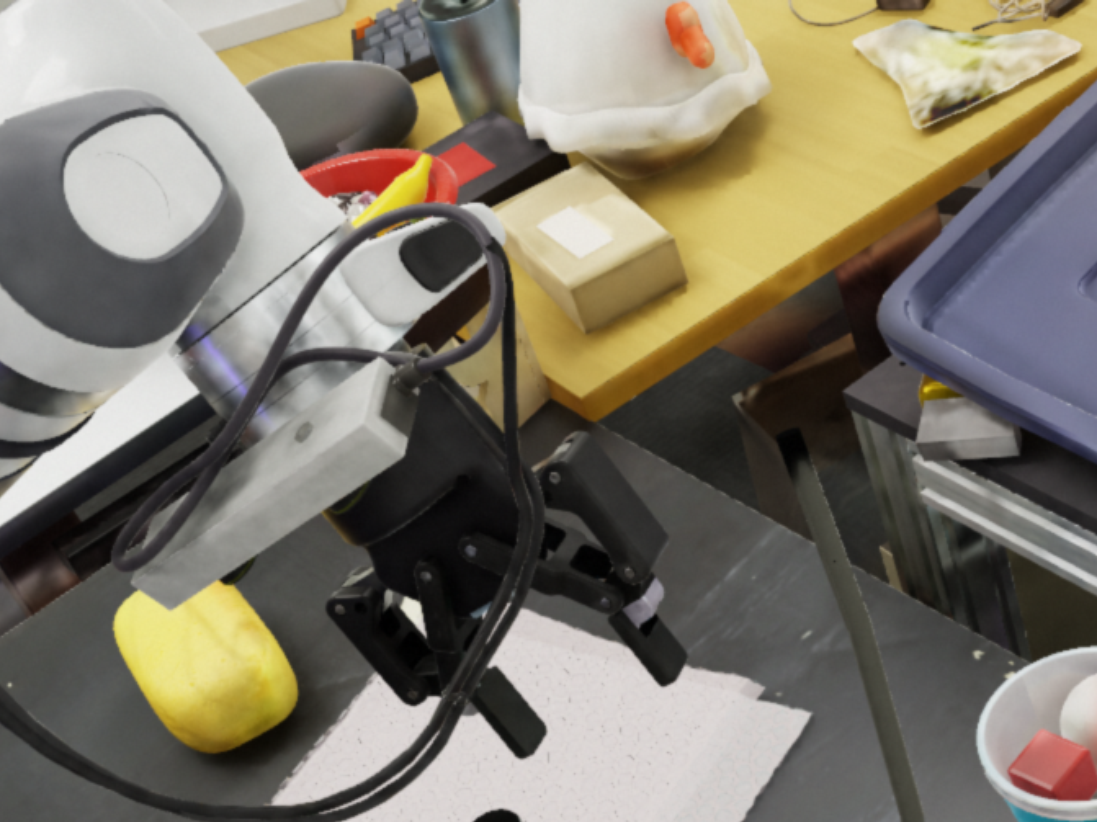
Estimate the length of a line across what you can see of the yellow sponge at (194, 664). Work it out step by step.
True size ≈ 8.2 cm
Edge pixels: (143, 695), (263, 624)
Size in pixels = √((263 - 143)² + (695 - 624)²) = 139 px
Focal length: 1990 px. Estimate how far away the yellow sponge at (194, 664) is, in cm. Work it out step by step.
Depth = focal length · true size / size in pixels = 1990 · 8.2 / 139 = 117.4 cm
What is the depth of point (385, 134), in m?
1.639
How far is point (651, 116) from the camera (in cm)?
144.6
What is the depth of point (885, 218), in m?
1.408
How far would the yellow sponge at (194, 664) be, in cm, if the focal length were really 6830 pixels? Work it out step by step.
Depth = focal length · true size / size in pixels = 6830 · 8.2 / 139 = 402.9 cm
